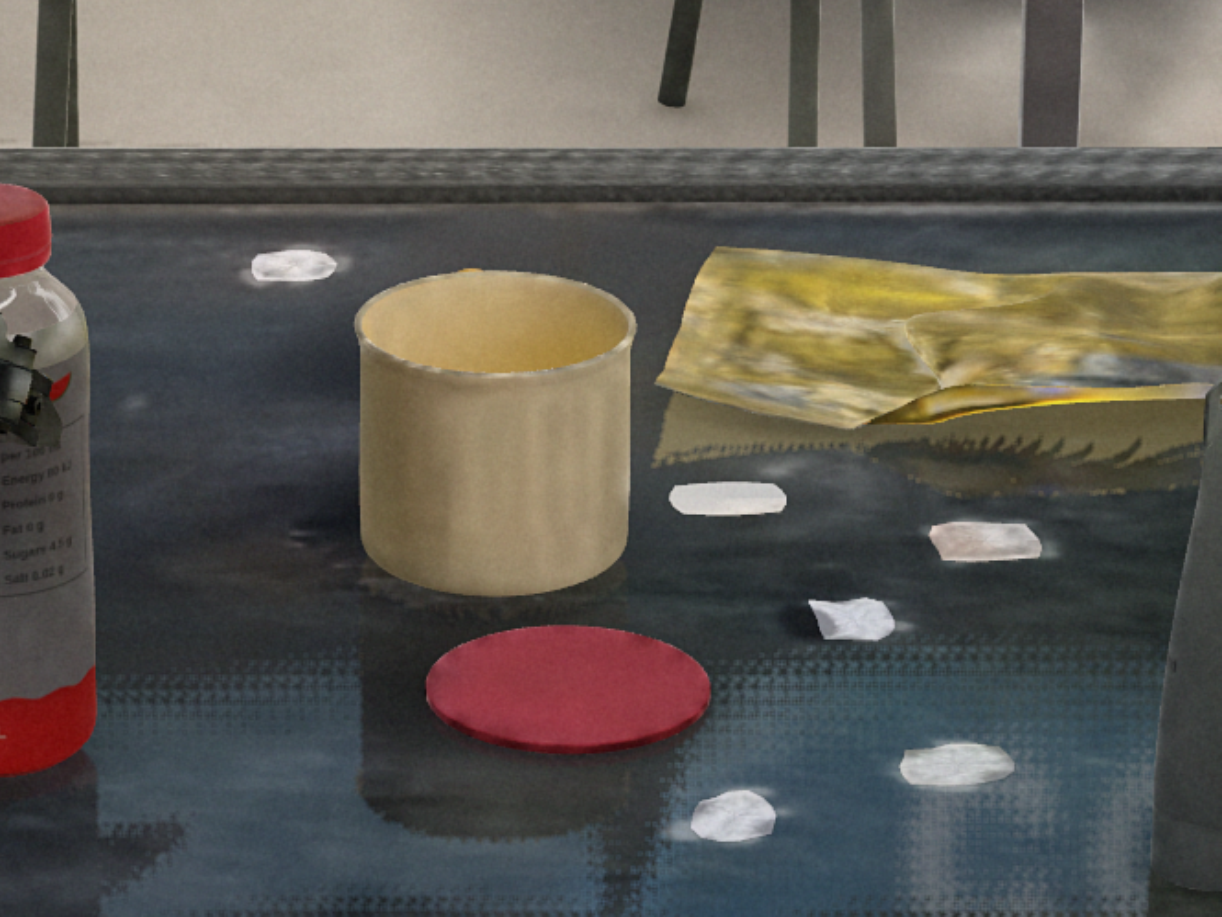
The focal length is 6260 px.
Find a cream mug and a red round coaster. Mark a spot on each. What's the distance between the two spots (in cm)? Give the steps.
Cream mug: pixel (458, 394), depth: about 202.2 cm
Red round coaster: pixel (647, 699), depth: about 197.5 cm
Difference across the image: about 11.2 cm
Depth difference = 202.2 - 197.5 = 4.7 cm
Distance = sqrt(difference across the image^2 + depth difference^2) = sqrt(11.2^2 + 4.7^2) = 12.1 cm
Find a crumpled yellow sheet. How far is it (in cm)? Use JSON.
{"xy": [1013, 328], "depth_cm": 222.8}
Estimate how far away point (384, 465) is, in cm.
205.0
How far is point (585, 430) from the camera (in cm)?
203.6
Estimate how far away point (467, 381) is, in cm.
201.8
